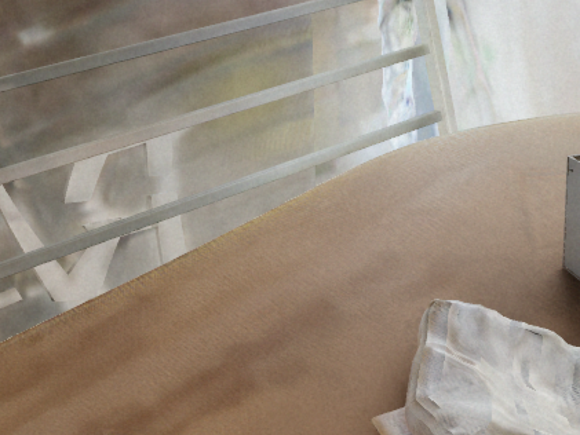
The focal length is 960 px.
**Which has the lower depth value, the spot at (464, 315) or the spot at (514, 428)?**
the spot at (514, 428)

**What's the camera's distance to the spot at (460, 337)?**
roughly 0.583 m

**how far is the spot at (547, 399) from the spot at (537, 383) in real life**
roughly 0.019 m

**How far into the scene is the spot at (568, 426), counting from the camera?**
roughly 0.535 m

**How far is the spot at (537, 383) from where the picture was taken?**
roughly 0.575 m

**How far off is the spot at (434, 346) from whoever took this picture?**
roughly 0.563 m

